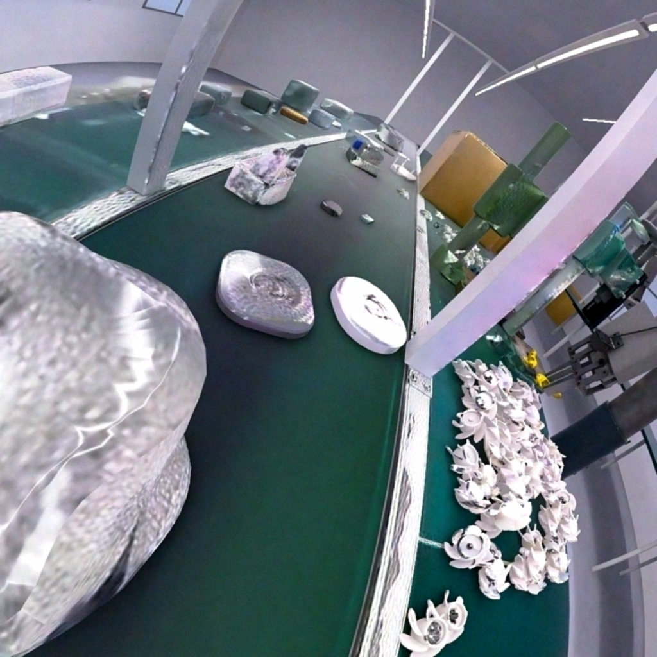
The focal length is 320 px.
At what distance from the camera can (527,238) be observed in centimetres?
27.6

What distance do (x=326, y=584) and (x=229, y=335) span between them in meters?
0.229

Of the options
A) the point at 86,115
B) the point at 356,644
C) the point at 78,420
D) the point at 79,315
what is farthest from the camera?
the point at 86,115

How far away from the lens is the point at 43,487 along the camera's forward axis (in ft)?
0.229

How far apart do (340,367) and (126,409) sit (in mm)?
253

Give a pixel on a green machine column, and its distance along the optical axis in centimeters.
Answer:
[508, 192], 55.4 centimeters

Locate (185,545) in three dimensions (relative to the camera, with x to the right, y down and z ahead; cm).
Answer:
(-9.1, 13.9, 16.0)

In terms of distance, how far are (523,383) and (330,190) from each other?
56.7 cm

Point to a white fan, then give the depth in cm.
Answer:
[561,566], 23.0 cm

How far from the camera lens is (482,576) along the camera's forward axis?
0.223m

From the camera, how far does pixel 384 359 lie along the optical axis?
39.1cm

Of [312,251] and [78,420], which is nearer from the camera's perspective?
[78,420]

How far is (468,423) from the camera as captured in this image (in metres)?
0.350

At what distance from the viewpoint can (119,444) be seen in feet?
0.326

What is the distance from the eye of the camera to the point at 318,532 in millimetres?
212

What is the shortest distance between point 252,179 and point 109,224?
0.749 feet

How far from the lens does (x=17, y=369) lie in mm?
88

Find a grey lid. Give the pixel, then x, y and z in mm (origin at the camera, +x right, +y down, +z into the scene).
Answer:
[253,283], at (-79, -48, 331)

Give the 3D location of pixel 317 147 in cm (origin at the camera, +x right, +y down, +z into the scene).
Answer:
(-3.6, -58.0, 92.3)

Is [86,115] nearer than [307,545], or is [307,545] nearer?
[307,545]
